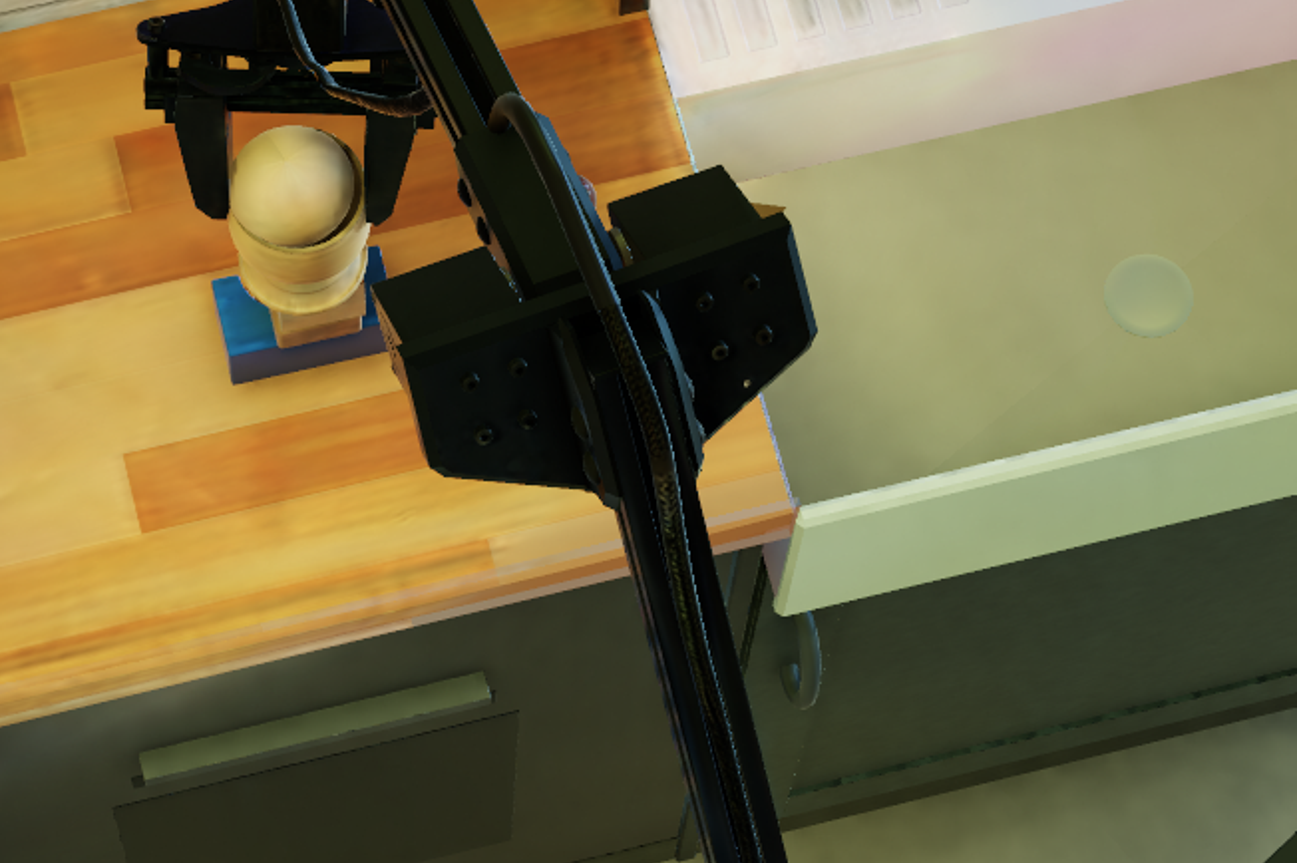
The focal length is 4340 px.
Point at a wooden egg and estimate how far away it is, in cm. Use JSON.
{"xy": [295, 175], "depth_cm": 138.8}
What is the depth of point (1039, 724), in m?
1.956
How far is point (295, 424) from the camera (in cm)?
152.5
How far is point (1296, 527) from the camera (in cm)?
175.8
